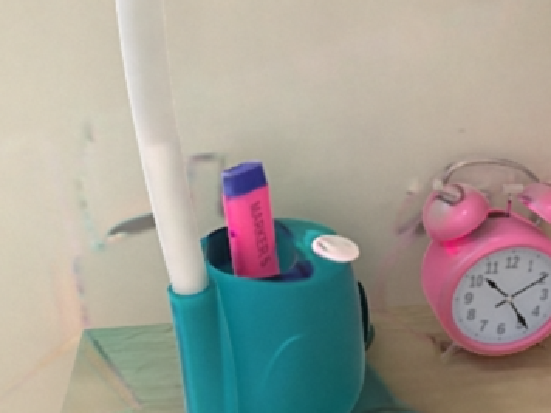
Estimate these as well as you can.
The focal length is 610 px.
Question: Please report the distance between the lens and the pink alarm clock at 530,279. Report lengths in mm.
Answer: 363 mm

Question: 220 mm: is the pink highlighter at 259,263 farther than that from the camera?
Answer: Yes

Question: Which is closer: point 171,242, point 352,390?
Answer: Point 171,242

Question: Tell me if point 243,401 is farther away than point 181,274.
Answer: Yes

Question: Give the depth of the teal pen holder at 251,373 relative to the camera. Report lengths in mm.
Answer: 307 mm

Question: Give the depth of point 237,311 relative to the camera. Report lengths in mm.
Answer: 293 mm

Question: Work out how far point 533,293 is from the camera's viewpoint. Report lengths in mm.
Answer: 367 mm

